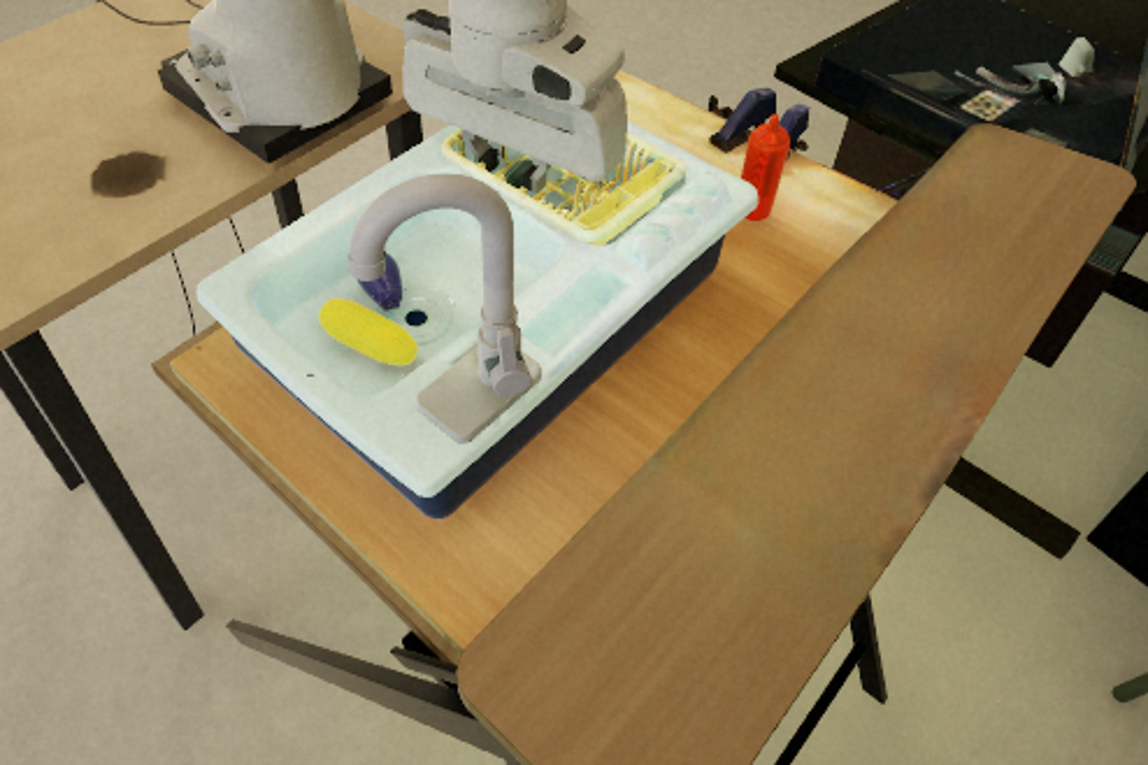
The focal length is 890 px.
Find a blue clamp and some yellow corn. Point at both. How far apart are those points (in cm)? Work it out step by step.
Blue clamp: at (765, 98), depth: about 90.0 cm
Yellow corn: at (352, 329), depth: about 68.1 cm
Difference across the image: about 44.2 cm
Depth difference = 90.0 - 68.1 = 21.9 cm
Distance = sqrt(difference across the image^2 + depth difference^2) = sqrt(44.2^2 + 21.9^2) = 49.3 cm
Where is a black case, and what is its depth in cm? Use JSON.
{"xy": [916, 94], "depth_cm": 105.5}
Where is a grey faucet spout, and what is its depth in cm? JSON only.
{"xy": [445, 189], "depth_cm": 46.7}
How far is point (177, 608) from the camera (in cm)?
129.7
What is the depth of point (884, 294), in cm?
63.6
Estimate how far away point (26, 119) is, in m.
1.005
